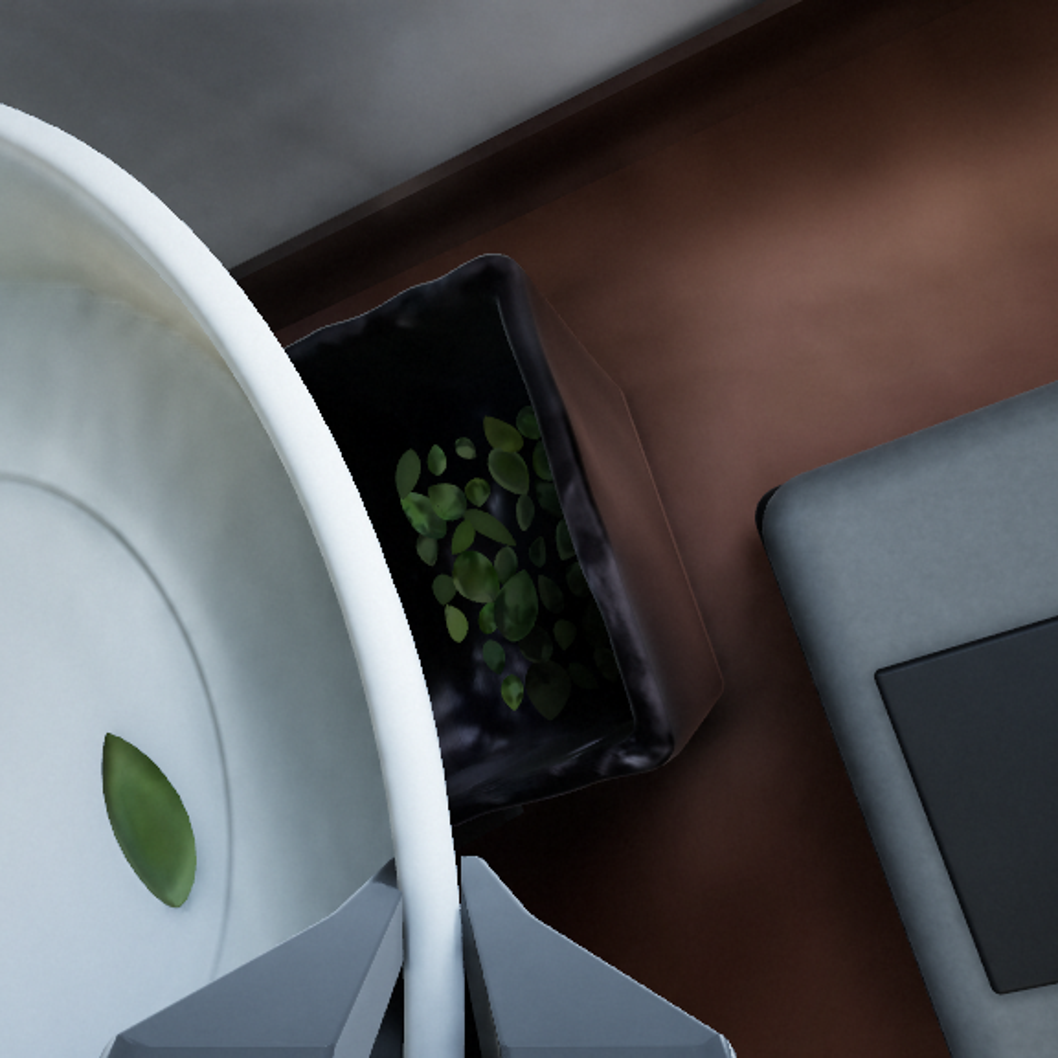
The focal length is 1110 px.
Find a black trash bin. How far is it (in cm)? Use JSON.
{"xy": [483, 348], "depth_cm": 75.1}
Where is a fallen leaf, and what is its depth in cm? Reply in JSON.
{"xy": [474, 586], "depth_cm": 79.8}
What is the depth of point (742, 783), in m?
0.904
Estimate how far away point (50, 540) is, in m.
0.241
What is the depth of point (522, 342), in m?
0.648
